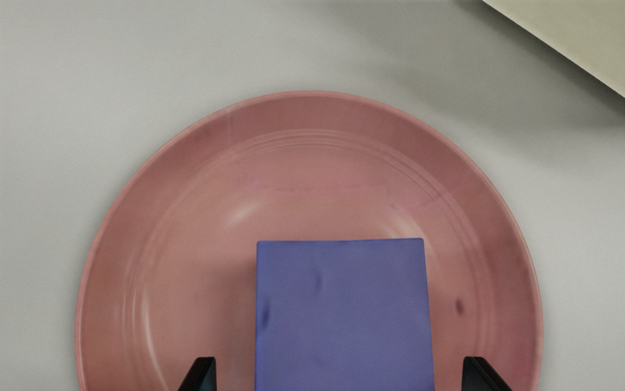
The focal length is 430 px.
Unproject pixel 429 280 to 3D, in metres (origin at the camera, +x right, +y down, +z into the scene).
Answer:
(0.057, 0.041, 0.211)

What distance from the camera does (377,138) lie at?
216 mm

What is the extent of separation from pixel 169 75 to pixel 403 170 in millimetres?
137

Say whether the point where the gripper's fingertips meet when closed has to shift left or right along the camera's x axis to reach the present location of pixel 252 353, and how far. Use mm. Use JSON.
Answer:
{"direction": "left", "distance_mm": 38}

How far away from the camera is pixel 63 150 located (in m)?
0.230

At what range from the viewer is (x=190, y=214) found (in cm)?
21.7

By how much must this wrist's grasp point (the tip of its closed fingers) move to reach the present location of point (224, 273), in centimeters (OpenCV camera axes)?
(-5.2, -2.7, 4.6)

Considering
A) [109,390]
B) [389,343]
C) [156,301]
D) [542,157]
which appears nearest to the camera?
[389,343]

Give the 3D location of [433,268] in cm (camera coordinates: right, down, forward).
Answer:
(5.9, 3.6, 21.3)

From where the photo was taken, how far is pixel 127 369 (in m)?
0.193

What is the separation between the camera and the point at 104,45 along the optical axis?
0.244m

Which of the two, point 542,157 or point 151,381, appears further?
point 542,157

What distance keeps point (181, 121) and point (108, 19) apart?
7.7 centimetres

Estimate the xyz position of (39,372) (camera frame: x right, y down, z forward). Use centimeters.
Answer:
(-12.9, 8.4, 20.6)

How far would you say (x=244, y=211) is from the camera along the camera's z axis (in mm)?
218

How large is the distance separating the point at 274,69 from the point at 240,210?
82mm

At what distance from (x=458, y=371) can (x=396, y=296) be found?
0.078m

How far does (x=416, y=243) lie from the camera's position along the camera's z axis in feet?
0.508

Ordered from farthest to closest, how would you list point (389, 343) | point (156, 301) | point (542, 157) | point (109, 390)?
point (542, 157) → point (156, 301) → point (109, 390) → point (389, 343)

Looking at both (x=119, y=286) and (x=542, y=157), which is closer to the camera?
(x=119, y=286)

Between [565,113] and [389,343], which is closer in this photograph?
[389,343]

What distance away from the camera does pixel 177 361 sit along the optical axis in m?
0.202

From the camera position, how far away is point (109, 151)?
0.230 m

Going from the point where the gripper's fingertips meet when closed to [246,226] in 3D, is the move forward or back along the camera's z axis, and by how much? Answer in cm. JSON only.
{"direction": "forward", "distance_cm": 5.2}

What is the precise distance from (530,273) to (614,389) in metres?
0.077

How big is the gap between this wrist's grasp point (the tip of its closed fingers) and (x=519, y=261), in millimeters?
94

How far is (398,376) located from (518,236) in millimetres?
89
